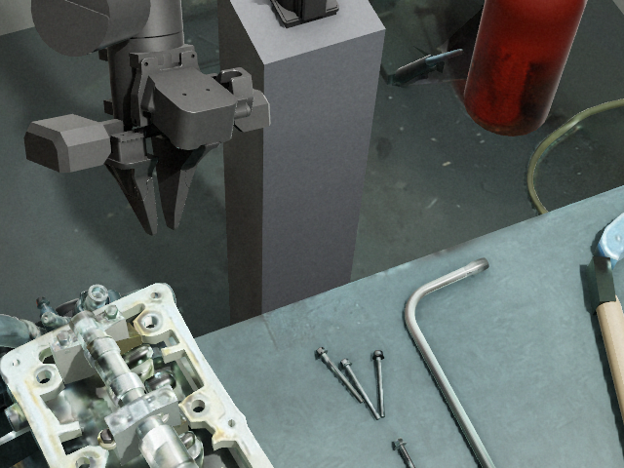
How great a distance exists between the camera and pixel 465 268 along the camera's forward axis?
1.009 m

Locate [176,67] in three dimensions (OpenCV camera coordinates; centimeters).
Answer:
(-9.8, -12.1, 80.8)

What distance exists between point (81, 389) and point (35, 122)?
213 mm

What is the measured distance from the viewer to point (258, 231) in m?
1.437

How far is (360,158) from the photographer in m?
1.371

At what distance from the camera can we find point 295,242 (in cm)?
147.3

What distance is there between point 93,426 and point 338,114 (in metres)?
0.550

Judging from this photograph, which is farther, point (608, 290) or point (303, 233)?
point (303, 233)

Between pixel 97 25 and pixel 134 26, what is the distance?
0.042 m

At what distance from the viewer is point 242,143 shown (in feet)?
4.473

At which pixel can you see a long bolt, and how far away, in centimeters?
[323,351], 95.8 centimeters

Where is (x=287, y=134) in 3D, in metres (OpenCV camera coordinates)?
(-0.028, -0.114, 1.265)

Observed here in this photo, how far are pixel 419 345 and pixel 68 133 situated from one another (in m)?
0.368

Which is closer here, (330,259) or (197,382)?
(197,382)

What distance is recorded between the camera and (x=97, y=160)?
2.570 ft

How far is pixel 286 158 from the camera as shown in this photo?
130.4 cm

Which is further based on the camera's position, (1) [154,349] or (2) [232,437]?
(1) [154,349]

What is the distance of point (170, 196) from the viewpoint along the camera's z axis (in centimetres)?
86.7
